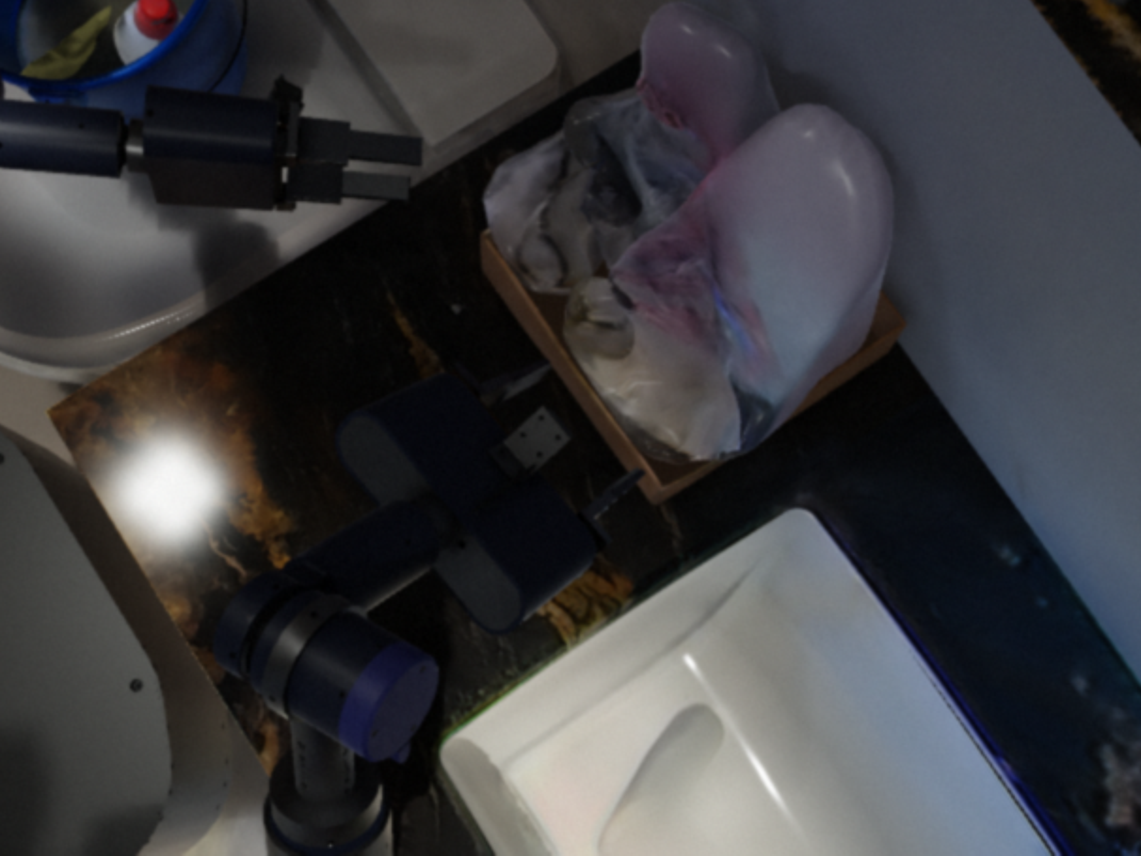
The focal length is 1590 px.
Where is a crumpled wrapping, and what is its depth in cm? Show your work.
Pixel: (563, 254)
Edges: (517, 154), (585, 278)
Size in the image = √((585 - 517)² + (278 - 154)²) = 141 px
Physical size ≈ 10.5 cm
Distance = focal length · physical size / size in the image = 1590 · 10.5 / 141 = 118.4 cm
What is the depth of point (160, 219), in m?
1.64
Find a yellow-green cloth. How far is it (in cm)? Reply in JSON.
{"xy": [48, 68], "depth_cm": 152.9}
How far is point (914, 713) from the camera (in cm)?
123.2
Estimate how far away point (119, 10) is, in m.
1.59
